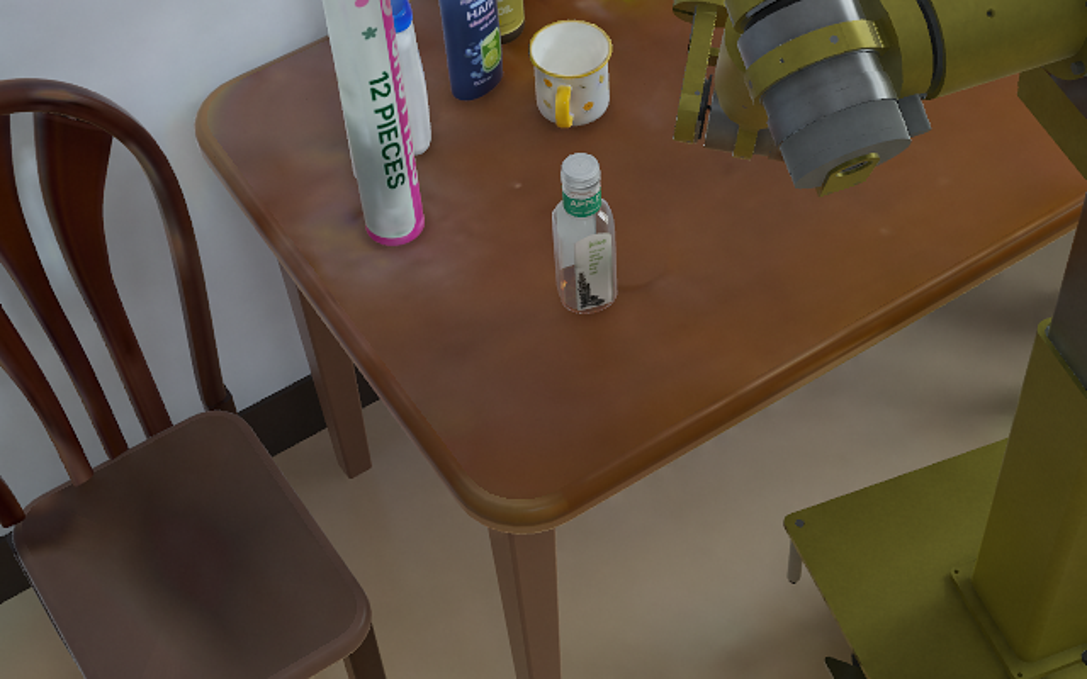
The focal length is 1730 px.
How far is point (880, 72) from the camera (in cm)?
128.4
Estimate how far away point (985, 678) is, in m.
2.158
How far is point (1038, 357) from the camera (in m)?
1.850
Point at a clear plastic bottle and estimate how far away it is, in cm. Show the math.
Location: (585, 272)
Edges: (554, 251), (616, 246)
Span in the image = sqrt((616 - 554)^2 + (251 - 246)^2) = 62 px
Real span ≈ 6.9 cm
Depth = focal length * real span / span in the image = 1730 * 6.9 / 62 = 192.5 cm
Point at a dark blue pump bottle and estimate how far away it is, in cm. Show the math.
Location: (471, 26)
Edges: (445, 51), (500, 45)
Span in the image = sqrt((500 - 445)^2 + (51 - 45)^2) = 55 px
Real span ≈ 7.0 cm
Depth = focal length * real span / span in the image = 1730 * 7.0 / 55 = 220.2 cm
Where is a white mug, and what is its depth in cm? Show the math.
Location: (561, 87)
Edges: (535, 73), (607, 73)
Span in the image = 607 - 535 = 72 px
Real span ≈ 8.7 cm
Depth = focal length * real span / span in the image = 1730 * 8.7 / 72 = 209.0 cm
